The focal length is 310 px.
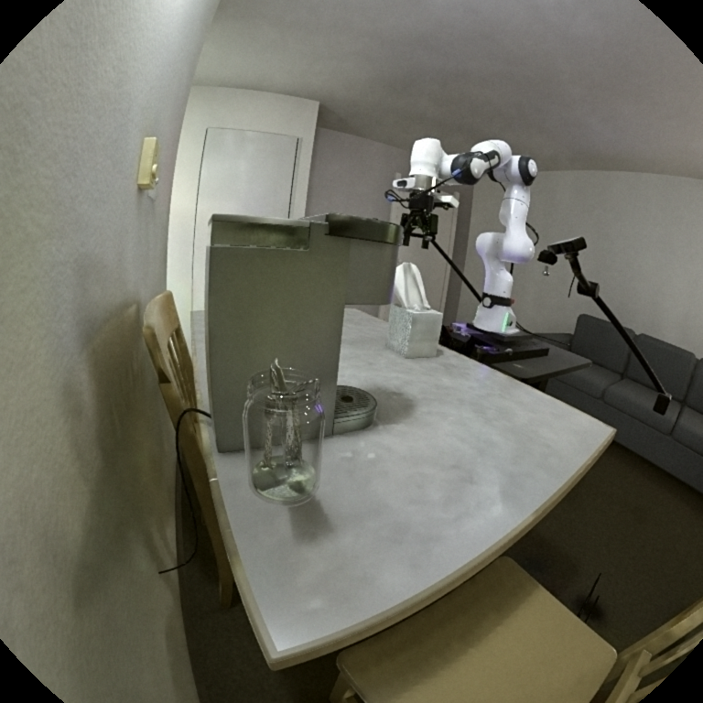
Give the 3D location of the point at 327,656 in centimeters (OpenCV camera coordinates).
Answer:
(-6.9, 87.3, 58.9)

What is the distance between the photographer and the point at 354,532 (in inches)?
11.03

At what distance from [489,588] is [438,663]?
20.2 centimetres

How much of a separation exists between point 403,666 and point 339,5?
2.398 metres

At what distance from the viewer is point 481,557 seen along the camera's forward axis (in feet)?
0.813

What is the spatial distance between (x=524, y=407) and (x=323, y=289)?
1.662 ft

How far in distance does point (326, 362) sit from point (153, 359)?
11.11 inches

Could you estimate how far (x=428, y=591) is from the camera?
21.3 centimetres

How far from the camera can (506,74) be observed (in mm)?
1294

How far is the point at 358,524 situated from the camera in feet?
0.957

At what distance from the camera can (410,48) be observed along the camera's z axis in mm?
1261

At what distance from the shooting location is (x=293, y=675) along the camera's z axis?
51.2cm

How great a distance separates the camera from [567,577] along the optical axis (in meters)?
0.809

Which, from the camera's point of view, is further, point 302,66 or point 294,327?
point 302,66

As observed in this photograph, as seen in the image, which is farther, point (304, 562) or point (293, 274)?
point (293, 274)

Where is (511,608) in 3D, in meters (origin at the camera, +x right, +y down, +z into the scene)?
(0.310, 0.499, 0.406)

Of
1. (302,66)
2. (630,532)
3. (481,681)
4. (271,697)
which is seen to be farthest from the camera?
(302,66)
